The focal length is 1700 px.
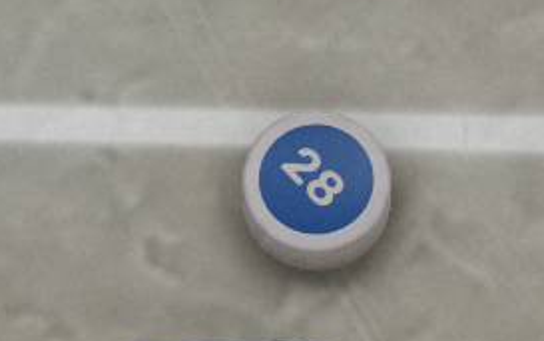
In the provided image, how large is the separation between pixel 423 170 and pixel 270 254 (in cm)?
3.6

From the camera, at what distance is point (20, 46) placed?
1.188 ft

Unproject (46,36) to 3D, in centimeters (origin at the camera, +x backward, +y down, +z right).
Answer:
(-36.3, -2.9, -4.8)

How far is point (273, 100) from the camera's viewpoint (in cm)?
35.7

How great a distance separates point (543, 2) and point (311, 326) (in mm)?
86

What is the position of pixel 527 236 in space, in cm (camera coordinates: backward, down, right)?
(-34.7, 1.3, 5.2)

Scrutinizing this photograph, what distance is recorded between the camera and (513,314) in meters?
0.342

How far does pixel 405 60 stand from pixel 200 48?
44 millimetres

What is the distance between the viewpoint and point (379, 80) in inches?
14.09

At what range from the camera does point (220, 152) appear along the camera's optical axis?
13.94 inches

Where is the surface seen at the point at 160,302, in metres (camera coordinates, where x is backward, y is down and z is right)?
(-0.345, 0.027, -0.023)

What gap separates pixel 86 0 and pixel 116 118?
28 mm

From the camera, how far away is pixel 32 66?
361 millimetres

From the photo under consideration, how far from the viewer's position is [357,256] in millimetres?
345

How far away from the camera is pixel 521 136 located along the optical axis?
1.159ft

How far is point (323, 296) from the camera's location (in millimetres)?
344
